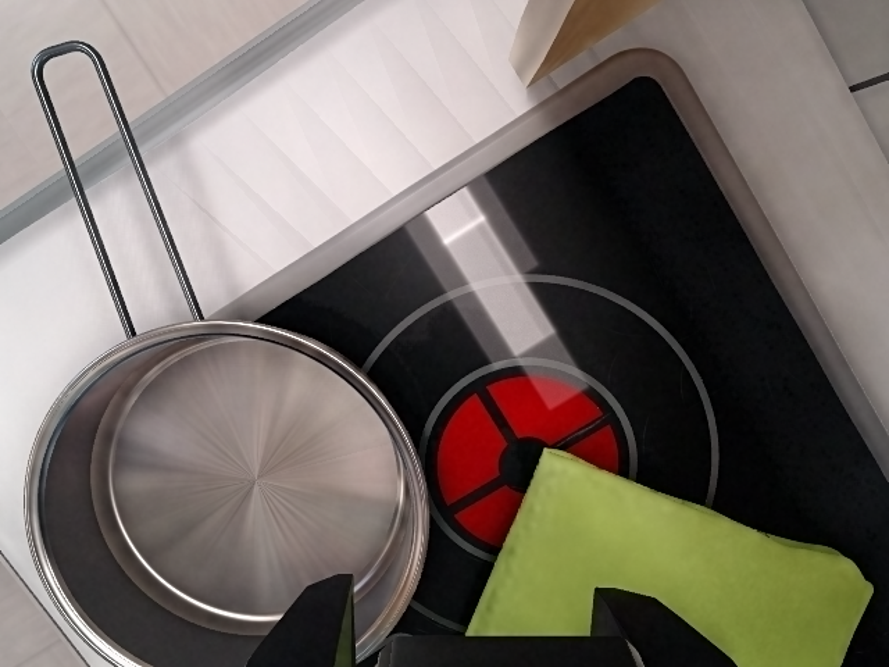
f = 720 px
Work out how the tool tip must move in its own frame to touch the silver pot at pixel (190, 417). Report lengths in cm. Use signs: + is right and down and forward.
-7.7, -2.5, 6.1
From the tips of the fingers, how far forward along the approach axis is point (554, 439) (cm)?
6.3
Please report the distance between the fingertips and point (557, 135). Report lengths in cm.
12.2
How far off is point (296, 574) from whoever took this picture (cm)?
20.6
Must the end effector translate rightward to align with point (554, 439)?
yes
How should I move, left or right, to get my gripper in line with point (296, 574)?
left
